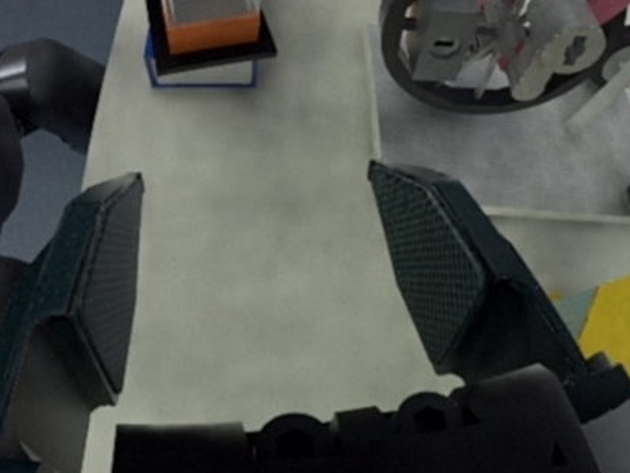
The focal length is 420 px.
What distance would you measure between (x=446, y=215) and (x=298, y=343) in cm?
14.4

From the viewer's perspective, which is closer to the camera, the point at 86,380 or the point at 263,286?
the point at 86,380

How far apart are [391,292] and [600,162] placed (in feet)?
0.622

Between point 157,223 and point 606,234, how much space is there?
0.296m

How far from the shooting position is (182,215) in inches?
8.24

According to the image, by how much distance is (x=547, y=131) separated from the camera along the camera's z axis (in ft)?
0.842

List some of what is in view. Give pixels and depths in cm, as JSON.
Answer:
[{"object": "trike", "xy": [572, 79], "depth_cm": 20.0}]

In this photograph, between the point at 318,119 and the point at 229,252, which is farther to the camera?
the point at 318,119

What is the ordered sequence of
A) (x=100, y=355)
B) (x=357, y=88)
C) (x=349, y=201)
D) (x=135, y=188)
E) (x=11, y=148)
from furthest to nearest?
(x=11, y=148) > (x=357, y=88) > (x=349, y=201) > (x=135, y=188) > (x=100, y=355)

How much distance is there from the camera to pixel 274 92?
24.1 centimetres

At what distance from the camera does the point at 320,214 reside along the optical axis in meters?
0.224

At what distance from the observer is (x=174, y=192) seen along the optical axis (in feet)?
0.695

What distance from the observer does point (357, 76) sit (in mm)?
255

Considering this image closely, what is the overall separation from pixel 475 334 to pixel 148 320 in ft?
0.534

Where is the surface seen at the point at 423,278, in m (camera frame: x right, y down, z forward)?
(0.022, 0.009, 0.083)

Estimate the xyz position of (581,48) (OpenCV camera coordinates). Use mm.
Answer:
(103, -63, 127)

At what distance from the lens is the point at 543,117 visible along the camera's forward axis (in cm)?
26.0

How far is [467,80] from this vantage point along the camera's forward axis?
255 millimetres
